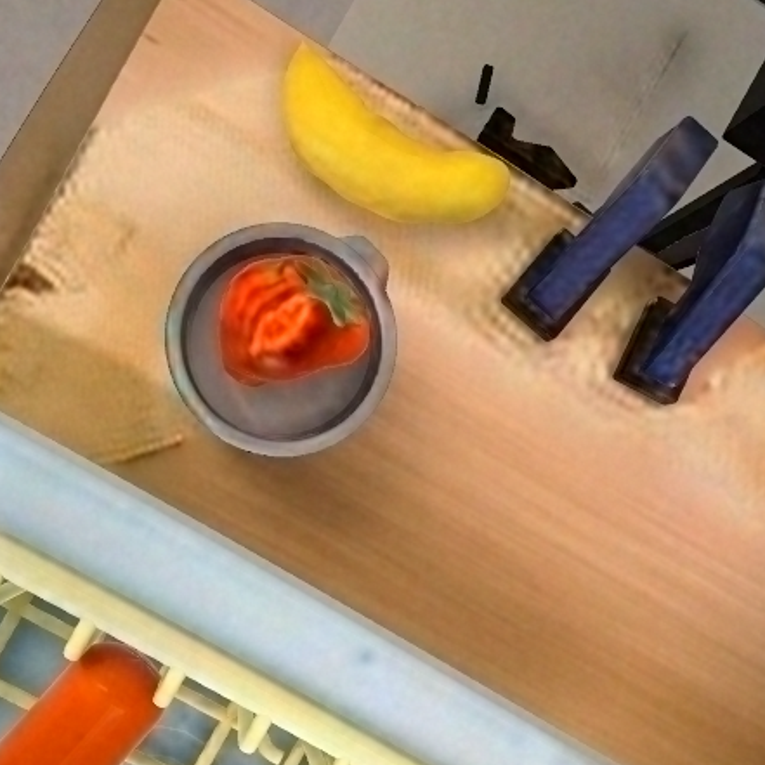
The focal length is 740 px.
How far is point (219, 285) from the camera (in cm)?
21.6
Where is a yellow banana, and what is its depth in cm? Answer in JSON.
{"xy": [314, 118], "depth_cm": 24.0}
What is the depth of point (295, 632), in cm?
18.8
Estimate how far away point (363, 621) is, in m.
0.20
